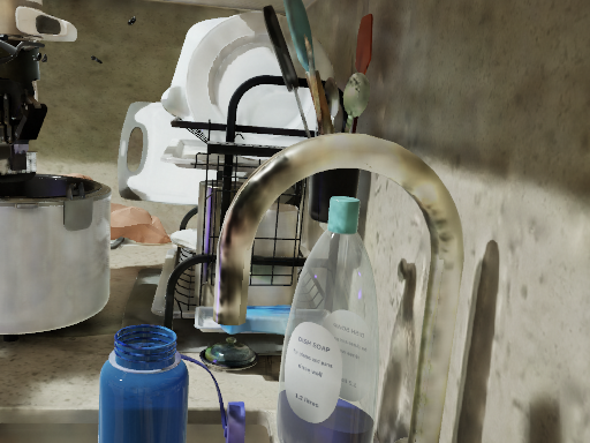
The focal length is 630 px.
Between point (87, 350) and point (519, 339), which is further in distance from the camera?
point (87, 350)

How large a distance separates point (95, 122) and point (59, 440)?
993mm

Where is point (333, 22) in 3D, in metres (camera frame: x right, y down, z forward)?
(0.070, -0.358, 1.134)

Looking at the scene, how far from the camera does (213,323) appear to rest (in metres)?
0.872

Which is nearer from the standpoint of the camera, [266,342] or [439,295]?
[439,295]

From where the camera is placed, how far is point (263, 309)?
2.880 feet

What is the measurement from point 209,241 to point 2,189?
0.402 metres

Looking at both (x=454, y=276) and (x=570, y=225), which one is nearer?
(x=570, y=225)

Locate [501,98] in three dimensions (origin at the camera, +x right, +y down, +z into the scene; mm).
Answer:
(158, -94, 480)

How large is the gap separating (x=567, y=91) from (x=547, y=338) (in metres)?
0.156

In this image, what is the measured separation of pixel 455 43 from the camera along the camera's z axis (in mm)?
575

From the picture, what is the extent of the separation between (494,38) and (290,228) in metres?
0.497

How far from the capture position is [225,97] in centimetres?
92.4

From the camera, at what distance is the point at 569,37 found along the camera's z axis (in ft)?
1.295

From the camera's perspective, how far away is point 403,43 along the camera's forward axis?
2.380ft

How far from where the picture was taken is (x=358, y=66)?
829mm

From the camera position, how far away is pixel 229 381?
84.2cm

